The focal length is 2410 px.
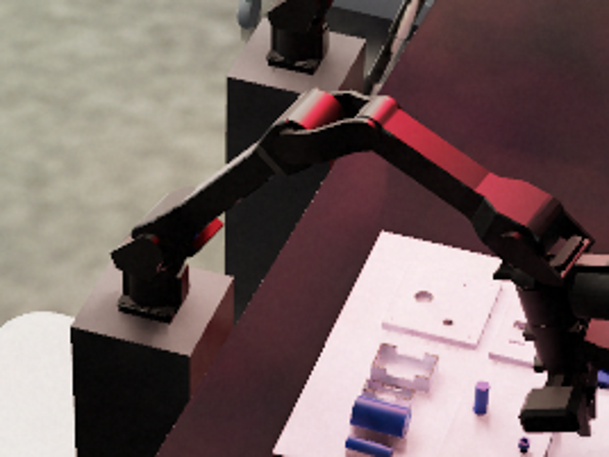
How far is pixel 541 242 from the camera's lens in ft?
7.645

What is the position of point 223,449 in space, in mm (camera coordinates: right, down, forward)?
(-84, 230, 2534)

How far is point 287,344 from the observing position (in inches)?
104.73

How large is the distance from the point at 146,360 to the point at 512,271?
1.593ft

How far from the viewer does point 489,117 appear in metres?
2.991

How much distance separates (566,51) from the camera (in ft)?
10.185

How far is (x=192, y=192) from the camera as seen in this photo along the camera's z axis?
2.587 m

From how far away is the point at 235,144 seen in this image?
310.7cm

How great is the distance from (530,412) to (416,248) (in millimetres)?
440

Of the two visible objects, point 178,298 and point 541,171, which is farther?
point 541,171

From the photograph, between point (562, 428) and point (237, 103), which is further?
point (237, 103)

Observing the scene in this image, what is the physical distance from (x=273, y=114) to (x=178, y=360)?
50.5 centimetres

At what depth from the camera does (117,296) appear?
8.909 ft

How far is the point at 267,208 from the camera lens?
10.353 ft

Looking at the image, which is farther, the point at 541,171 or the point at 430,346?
the point at 541,171

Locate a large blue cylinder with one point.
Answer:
[376,412]

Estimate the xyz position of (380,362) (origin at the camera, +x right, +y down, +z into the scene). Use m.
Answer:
(0.083, 0.146, 2.628)

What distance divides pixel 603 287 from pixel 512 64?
795 millimetres
